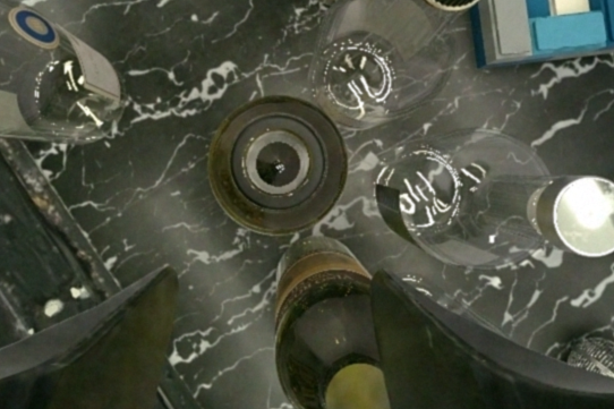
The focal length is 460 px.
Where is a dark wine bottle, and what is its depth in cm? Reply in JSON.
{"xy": [278, 153], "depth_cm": 39.7}
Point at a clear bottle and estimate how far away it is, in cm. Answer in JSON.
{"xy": [492, 196], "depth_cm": 24.3}
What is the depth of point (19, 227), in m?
0.421
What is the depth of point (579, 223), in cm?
18.6
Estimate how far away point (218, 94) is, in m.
0.426
